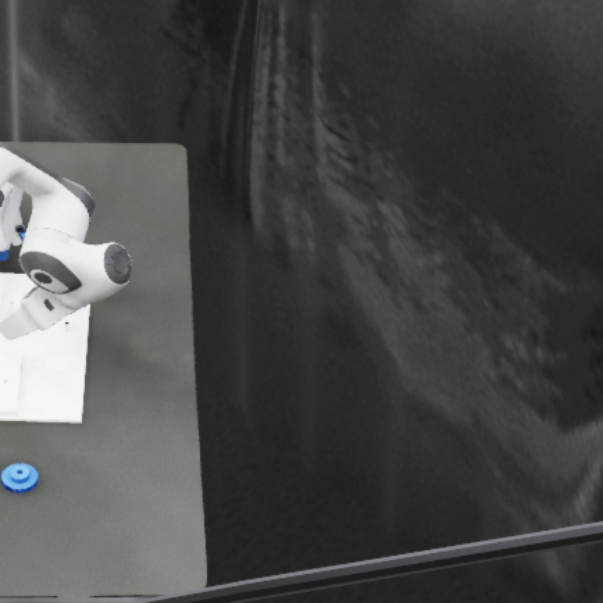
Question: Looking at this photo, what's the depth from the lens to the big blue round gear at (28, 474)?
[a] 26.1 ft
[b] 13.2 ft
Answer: b

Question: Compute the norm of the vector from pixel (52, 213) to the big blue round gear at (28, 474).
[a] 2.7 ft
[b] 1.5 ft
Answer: b

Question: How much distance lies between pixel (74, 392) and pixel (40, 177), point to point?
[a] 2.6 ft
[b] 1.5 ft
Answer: b

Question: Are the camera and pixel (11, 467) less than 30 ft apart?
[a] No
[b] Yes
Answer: b

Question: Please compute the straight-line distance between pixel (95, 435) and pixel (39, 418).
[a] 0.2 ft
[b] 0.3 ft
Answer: b

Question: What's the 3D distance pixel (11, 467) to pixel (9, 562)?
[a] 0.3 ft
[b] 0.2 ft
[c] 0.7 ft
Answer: c

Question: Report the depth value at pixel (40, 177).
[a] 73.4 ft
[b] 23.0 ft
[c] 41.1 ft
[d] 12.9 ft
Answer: d

